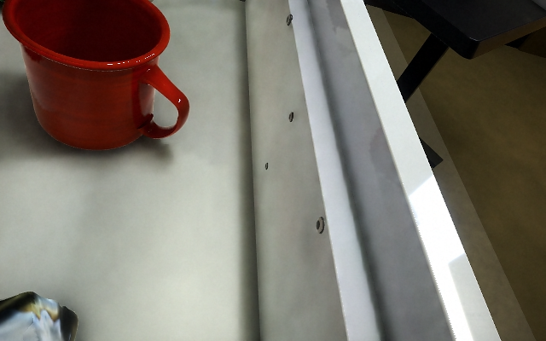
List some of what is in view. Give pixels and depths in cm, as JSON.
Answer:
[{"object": "red mug", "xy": [104, 53], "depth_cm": 29.4}]

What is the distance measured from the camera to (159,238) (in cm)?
24.6

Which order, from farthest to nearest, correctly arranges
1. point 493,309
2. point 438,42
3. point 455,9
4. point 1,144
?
point 438,42, point 493,309, point 455,9, point 1,144

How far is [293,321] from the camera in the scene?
18.1cm

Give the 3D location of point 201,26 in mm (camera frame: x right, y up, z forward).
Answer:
(-77, 156, 405)

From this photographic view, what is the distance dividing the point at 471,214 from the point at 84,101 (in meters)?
1.567

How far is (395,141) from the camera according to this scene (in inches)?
6.17

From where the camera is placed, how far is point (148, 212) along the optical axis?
25.5cm

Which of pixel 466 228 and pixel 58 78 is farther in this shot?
pixel 466 228

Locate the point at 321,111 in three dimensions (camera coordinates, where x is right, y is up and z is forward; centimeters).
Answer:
(2.6, 3.2, 20.6)

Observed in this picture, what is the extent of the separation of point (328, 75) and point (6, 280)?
0.214 m

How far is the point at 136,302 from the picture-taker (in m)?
0.219

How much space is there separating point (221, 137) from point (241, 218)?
0.256 ft

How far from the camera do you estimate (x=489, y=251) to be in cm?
139.7

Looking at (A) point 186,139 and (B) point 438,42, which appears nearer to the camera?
(A) point 186,139

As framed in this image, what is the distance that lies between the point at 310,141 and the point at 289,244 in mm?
56

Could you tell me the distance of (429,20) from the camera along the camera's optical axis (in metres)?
0.469

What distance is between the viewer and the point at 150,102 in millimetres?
272
